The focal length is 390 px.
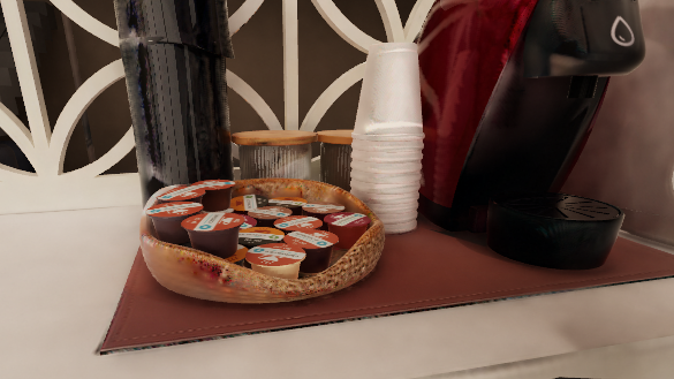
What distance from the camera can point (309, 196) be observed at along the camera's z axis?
455 mm

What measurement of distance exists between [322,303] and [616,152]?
0.383 metres

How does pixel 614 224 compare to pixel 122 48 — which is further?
pixel 122 48

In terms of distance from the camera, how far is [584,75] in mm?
352

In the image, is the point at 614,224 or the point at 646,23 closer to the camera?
the point at 614,224

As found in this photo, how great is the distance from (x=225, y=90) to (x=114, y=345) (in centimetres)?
31.5

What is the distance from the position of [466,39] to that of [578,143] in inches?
6.13

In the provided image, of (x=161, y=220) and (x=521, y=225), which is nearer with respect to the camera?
(x=161, y=220)

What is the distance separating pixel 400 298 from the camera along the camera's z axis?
288mm

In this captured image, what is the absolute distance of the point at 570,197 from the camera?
41.6 centimetres

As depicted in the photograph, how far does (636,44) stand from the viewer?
13.04 inches

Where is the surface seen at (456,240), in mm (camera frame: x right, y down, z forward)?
(118, 57, 418)

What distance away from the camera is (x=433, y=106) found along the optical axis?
1.487 ft

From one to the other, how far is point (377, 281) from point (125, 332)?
188 mm

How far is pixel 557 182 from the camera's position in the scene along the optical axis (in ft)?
1.484

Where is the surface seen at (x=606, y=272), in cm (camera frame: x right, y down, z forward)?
(22.1, 7.4, 34.9)

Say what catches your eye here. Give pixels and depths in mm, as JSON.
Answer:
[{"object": "white disposable cup", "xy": [399, 122], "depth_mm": 407}, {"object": "brown leather mat", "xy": [453, 278], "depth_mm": 327}, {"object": "black coffee machine tray", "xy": [578, 219], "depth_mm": 342}, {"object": "brown basket", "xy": [202, 267], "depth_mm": 253}]

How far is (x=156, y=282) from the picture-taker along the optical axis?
0.296 meters
